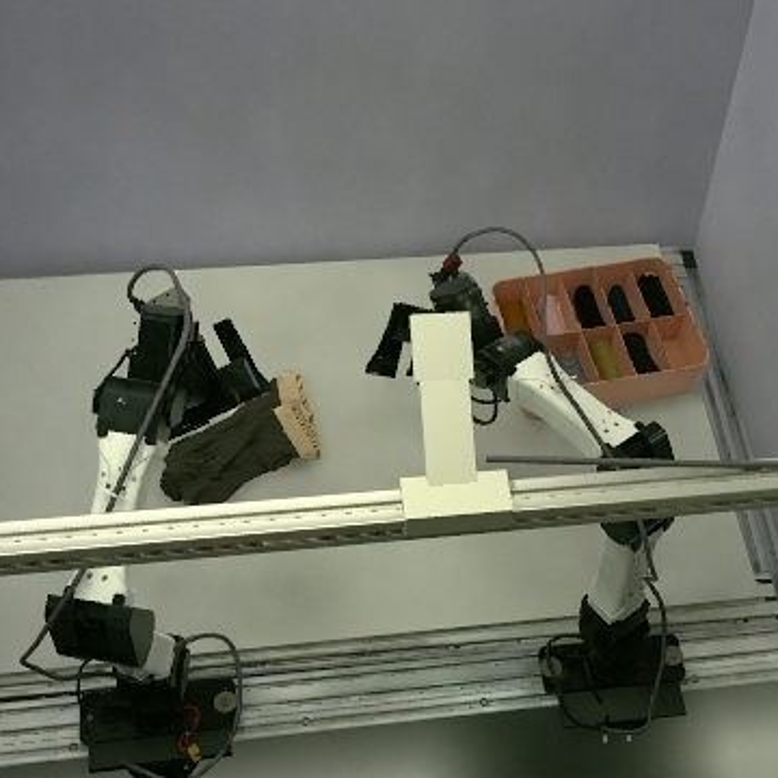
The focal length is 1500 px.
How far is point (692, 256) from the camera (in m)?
2.65
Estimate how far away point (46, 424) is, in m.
2.24
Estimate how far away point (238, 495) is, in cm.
219.8
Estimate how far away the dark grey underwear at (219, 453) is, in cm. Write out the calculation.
Real size: about 25.4 cm
Edges: (160, 481), (311, 410)
Size in pixels = sqrt((311 - 160)^2 + (481 - 410)^2) = 167 px
Distance from the camera = focal length * real size / size in pixels = 1500 * 25.4 / 167 = 228.1 cm
